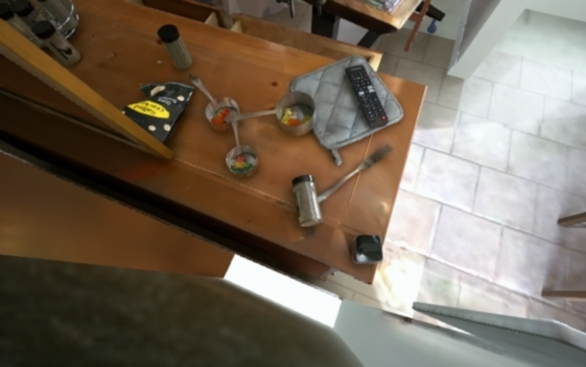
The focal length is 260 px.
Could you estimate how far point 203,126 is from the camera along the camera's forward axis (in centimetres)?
59.5

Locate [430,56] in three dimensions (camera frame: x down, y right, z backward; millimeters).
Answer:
(-872, 947, -1792)

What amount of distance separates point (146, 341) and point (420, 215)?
1396 mm

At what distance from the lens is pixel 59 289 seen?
0.994 feet

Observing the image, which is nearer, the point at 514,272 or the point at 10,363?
the point at 10,363

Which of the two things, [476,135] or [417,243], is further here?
[476,135]

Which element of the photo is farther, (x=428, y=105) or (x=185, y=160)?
(x=428, y=105)

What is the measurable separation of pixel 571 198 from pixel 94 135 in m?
2.120

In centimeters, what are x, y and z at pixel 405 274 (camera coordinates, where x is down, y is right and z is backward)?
(44.8, 55.2, -128.3)

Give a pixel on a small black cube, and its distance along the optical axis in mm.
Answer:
(369, 243), 436 mm

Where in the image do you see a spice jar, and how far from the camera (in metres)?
(308, 196), 0.480 metres

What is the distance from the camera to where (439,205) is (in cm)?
140.7

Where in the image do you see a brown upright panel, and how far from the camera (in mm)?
(39, 81), 375 mm

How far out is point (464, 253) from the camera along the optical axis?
1.312m

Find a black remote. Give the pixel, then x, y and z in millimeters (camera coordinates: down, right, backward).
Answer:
(369, 99), at (-183, 167, -571)

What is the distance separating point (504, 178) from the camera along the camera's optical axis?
4.768 ft

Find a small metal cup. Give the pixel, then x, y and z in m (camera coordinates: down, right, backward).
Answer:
[233, 153], at (-0.063, -0.126, -0.549)

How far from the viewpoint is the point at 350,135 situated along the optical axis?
0.565m

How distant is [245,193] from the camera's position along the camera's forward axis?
0.532 meters

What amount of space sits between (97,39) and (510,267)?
1.879 metres

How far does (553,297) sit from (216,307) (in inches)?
59.34

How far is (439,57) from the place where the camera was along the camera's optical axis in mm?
1787
